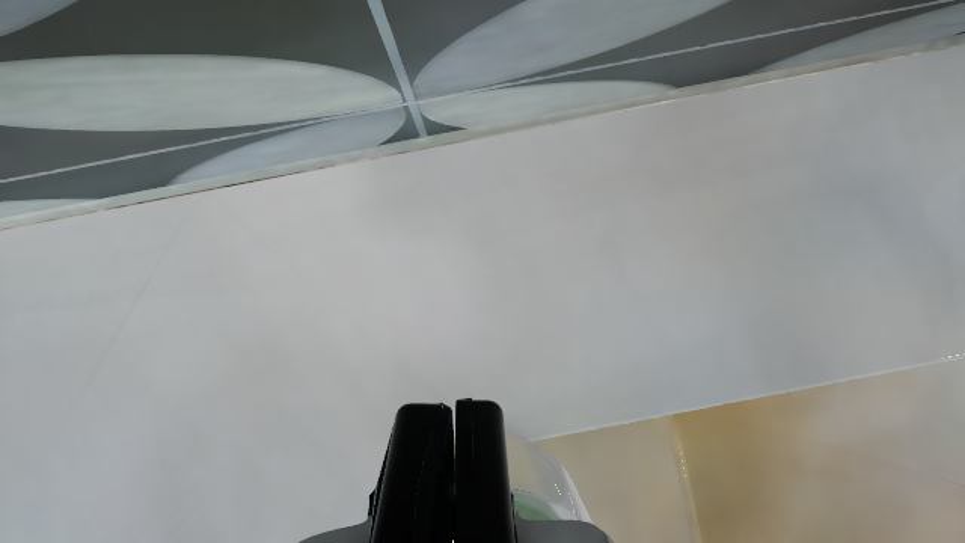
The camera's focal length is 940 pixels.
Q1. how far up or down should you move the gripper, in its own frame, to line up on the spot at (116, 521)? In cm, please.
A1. In the tool frame, the vertical correction needed to align with the spot at (116, 521) is 13.5 cm down.

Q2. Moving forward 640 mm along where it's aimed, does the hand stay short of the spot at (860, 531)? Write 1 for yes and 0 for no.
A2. 0

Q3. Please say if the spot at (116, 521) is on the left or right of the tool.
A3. It's left for the spot at (116, 521).

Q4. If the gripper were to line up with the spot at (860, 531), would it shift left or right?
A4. Right!

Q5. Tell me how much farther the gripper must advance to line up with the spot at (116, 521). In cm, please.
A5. About 19.2 cm, forward only.

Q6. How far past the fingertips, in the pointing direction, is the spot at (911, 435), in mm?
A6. 314 mm.

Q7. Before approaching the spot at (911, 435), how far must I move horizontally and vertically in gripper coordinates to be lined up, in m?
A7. Aligning the claw with the spot at (911, 435) in the tool frame takes 0.225 m to the right and 0.165 m down.

